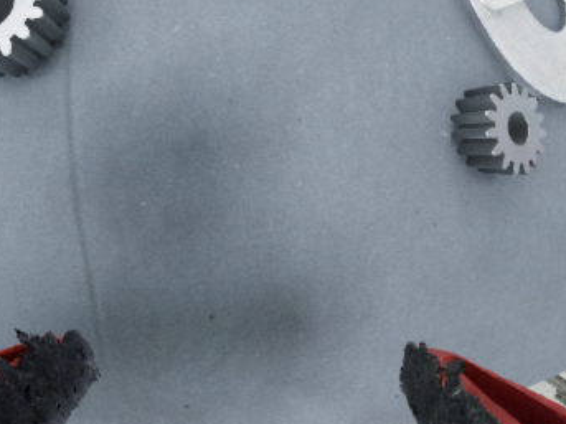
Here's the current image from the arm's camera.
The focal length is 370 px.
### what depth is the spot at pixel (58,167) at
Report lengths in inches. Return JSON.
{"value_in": 4.9}

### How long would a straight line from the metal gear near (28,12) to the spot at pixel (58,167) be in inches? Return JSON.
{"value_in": 2.4}

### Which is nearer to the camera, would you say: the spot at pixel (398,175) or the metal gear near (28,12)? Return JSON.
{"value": "metal gear near (28,12)"}

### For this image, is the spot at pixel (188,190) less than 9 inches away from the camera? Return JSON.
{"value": true}

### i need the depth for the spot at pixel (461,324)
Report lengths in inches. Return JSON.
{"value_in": 6.8}

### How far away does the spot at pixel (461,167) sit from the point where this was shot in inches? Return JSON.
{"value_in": 6.4}

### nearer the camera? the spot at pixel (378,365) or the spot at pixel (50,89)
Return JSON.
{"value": "spot at pixel (50,89)"}

